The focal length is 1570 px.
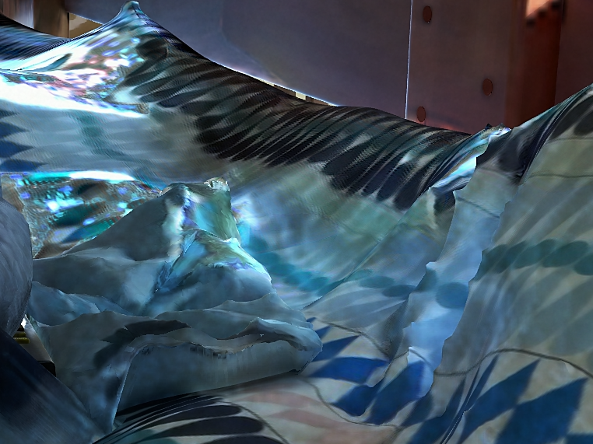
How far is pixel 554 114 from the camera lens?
706mm

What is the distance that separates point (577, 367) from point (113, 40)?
84.0cm

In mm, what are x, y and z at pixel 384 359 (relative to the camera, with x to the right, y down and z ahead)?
(37, 57, 653)

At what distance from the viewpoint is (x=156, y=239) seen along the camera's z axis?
0.78 meters

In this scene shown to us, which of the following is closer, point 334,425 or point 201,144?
point 334,425

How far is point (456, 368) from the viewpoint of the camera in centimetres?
57.2

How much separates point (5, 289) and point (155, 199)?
0.26 m

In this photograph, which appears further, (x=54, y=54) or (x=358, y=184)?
(x=54, y=54)

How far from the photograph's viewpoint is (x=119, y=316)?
61.5 cm

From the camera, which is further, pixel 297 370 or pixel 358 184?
pixel 358 184

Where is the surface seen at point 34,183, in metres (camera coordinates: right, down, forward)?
(-0.163, -0.024, 0.977)

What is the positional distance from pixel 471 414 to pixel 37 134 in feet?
2.02

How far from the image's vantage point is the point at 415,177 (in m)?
0.87

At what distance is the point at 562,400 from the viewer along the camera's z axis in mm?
465

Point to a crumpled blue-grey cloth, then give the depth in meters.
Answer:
[185, 324], 0.608 meters

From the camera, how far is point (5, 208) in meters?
0.61

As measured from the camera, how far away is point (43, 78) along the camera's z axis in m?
1.18

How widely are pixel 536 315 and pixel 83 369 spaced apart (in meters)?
0.18
